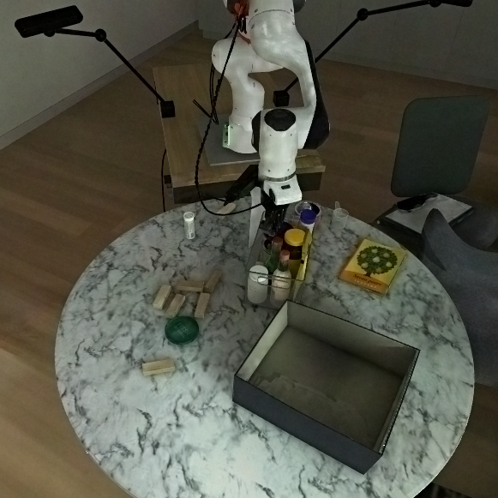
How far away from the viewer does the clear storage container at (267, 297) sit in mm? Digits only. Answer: 1205
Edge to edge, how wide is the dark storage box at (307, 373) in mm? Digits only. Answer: 320
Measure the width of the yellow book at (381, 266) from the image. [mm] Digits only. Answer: 134
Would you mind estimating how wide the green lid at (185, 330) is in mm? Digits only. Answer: 88
